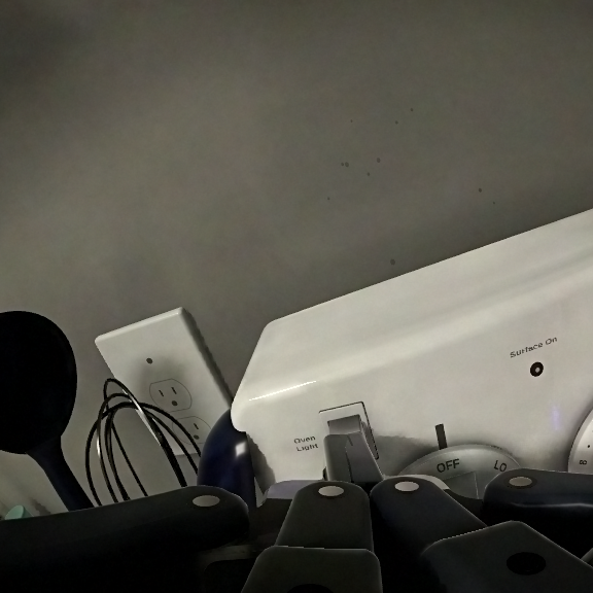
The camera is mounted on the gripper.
The TCP must translate sideways to align with pixel (219, 391), by 7 centimeters to the left.
From the hand camera's perspective, pixel (458, 263) is offset from the gripper centerline by 7 centimeters up.
The distance from the camera to the wire whisk is 13 centimeters.
The approach depth from the fingertips to pixel (458, 263) is about 4 centimeters.
Along the camera's viewing axis, pixel (219, 391) is 24 centimeters out.
Looking down the gripper's axis, the fingertips are behind pixel (542, 100) by 4 centimeters.
